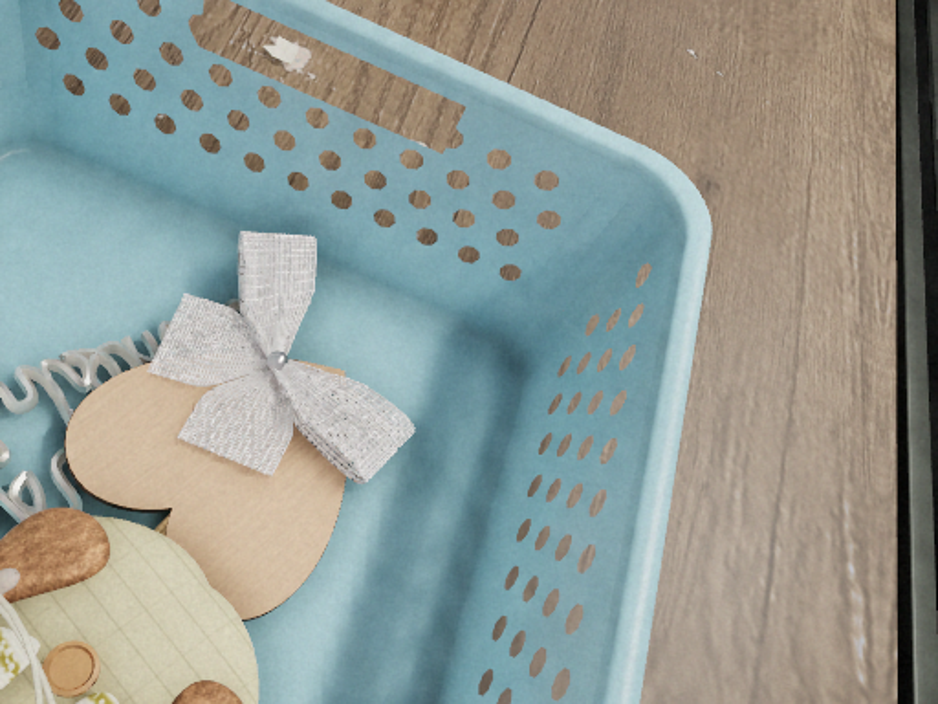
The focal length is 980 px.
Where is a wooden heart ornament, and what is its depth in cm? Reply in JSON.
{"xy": [114, 433], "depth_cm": 25.6}
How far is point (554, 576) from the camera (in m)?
0.229
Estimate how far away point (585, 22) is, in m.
0.428
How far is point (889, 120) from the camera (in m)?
0.464
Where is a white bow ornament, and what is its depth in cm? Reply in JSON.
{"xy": [224, 429], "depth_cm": 26.5}
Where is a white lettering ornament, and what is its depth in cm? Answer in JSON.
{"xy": [88, 382], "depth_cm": 26.6}
